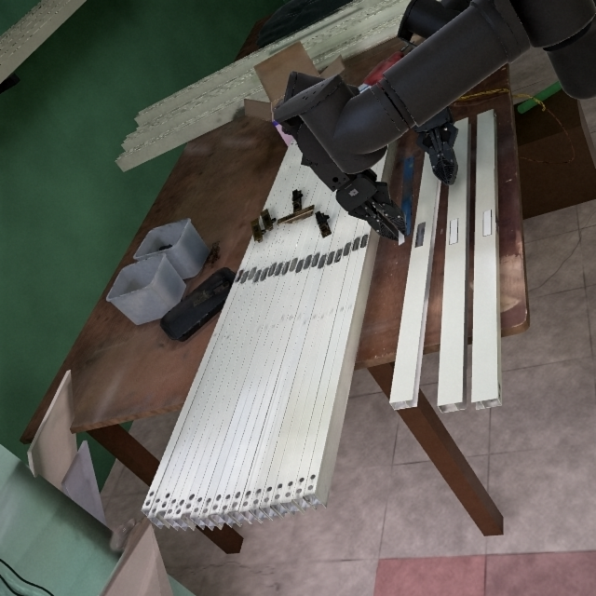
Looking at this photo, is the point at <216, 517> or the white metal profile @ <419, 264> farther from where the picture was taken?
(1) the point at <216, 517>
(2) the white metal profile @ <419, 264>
(2) the white metal profile @ <419, 264>
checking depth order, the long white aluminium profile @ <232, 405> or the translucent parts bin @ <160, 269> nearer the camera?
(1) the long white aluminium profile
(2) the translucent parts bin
(1) the long white aluminium profile
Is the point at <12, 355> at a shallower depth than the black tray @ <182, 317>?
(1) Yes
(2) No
(2) No
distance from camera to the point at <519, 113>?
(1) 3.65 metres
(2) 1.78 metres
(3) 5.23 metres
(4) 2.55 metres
(4) 2.55 metres
